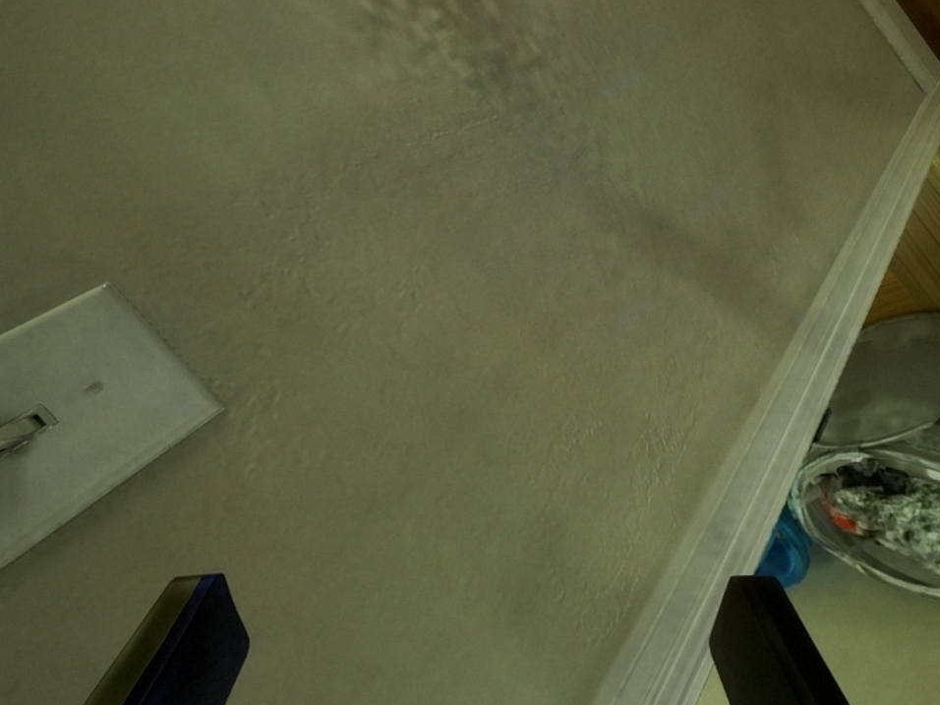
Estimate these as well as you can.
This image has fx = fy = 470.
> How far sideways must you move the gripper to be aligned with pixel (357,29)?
For pixel (357,29): 100 millimetres left.
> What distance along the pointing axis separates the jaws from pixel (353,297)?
Around 197 millimetres to go.
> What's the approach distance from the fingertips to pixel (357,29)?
Looks like 337 millimetres.
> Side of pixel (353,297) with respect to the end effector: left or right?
Left, no doubt.
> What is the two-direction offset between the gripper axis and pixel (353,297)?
It's 84 millimetres left and 20 millimetres down in the gripper's frame.
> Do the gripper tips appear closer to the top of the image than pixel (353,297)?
No.
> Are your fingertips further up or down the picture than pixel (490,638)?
The fingertips are further up in the picture.
